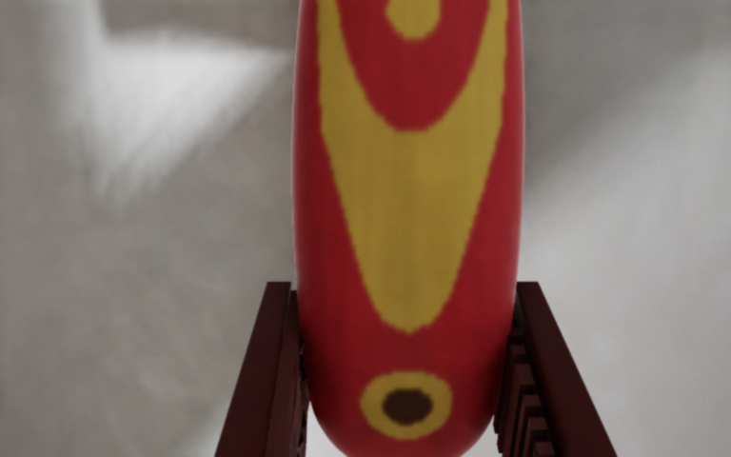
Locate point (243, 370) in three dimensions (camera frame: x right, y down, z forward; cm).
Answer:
(-1.6, 1.9, 9.7)

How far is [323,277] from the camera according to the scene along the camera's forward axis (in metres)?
0.097

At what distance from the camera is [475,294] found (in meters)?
0.097

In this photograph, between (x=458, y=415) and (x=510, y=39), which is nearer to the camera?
(x=510, y=39)

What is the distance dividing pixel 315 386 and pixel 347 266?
0.024 meters

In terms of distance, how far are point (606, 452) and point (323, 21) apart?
0.198ft

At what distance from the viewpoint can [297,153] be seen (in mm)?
94

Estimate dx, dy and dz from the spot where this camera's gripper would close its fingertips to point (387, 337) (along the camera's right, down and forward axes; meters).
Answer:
(-0.003, -0.004, -0.022)

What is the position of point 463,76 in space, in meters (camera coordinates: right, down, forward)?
(0.011, -0.018, 0.084)

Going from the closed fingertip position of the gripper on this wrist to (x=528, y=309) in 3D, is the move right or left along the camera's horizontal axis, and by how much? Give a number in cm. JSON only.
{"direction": "right", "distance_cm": 1.9}

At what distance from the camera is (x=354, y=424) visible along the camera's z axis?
0.352ft

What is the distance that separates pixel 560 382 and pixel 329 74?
5.0 cm

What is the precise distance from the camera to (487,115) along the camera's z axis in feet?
0.285

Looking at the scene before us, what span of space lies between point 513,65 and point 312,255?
0.035 m

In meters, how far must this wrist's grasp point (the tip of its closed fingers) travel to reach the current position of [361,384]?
0.019

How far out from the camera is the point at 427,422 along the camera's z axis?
0.106 m

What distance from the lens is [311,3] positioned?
85mm

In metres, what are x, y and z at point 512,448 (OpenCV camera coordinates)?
(0.021, 0.031, 0.103)

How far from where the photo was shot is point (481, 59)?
0.084 meters

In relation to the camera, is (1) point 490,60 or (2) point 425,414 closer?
(1) point 490,60

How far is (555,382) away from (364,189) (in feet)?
0.118

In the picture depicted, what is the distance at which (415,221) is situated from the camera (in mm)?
90
